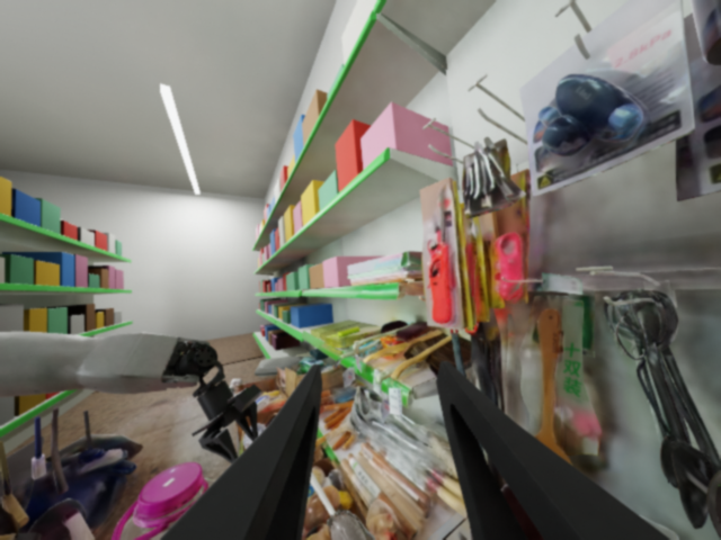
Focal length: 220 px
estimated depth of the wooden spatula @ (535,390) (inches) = 19.2
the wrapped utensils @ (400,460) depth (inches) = 27.2
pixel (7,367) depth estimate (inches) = 14.0
